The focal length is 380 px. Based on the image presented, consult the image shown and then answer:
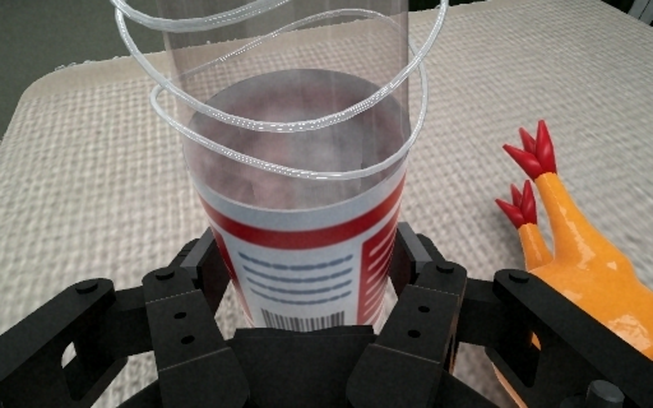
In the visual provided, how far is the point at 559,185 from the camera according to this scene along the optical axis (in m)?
0.20

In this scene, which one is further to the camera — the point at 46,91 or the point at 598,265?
the point at 46,91

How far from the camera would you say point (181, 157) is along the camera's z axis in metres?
0.32

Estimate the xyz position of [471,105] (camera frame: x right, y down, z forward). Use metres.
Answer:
(0.136, -0.093, 0.359)

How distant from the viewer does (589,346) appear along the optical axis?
0.251 feet

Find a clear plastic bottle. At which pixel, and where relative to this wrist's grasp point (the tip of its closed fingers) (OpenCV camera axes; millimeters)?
(281, 179), offset (-3, -23, -72)

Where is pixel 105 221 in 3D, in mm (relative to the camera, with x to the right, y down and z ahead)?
(-160, 12, 275)

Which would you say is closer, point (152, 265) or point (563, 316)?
point (563, 316)

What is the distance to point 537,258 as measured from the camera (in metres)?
0.22

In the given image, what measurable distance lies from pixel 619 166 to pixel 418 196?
0.17m

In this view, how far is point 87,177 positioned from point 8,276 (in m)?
0.09

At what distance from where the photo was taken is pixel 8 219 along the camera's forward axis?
0.28 metres

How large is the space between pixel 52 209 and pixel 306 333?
11.09 inches

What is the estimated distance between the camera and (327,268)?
0.340ft

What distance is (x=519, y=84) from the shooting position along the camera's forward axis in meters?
0.38

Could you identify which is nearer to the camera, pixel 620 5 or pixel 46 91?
pixel 46 91

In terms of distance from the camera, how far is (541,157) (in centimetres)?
20.3

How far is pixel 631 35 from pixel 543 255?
15.37 inches
